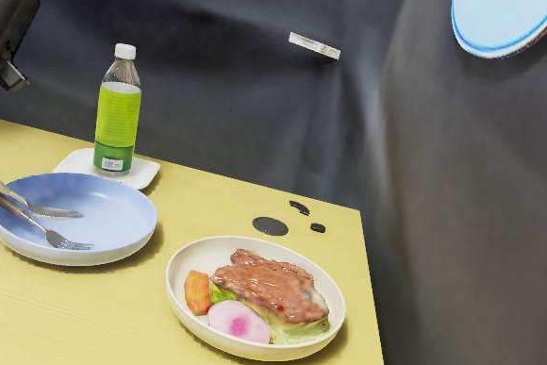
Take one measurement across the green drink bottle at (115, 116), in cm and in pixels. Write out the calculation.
Real size ≈ 6.2 cm
Edge pixels: (97, 114), (137, 119)
Size in the image = √((137 - 97)² + (119 - 114)²) = 40 px
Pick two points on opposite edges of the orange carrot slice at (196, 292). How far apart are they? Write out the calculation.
Real size ≈ 2.9 cm
Edge pixels: (184, 293), (209, 291)
Size in the image = √((209 - 184)² + (293 - 291)²) = 25 px
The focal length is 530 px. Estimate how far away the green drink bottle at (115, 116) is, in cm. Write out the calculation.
Distance = focal length × real size / size in the image = 530 × 6.2 / 40 = 82.2 cm
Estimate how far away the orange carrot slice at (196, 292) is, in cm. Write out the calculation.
Distance = focal length × real size / size in the image = 530 × 2.9 / 25 = 61.5 cm
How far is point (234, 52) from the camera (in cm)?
129.1
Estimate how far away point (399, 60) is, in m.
0.911
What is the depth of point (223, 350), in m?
0.522
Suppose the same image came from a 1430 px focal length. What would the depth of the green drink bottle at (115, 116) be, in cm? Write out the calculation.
Distance = focal length × real size / size in the image = 1430 × 6.2 / 40 = 221.7 cm
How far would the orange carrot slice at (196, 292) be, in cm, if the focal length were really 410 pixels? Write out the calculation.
Distance = focal length × real size / size in the image = 410 × 2.9 / 25 = 47.6 cm
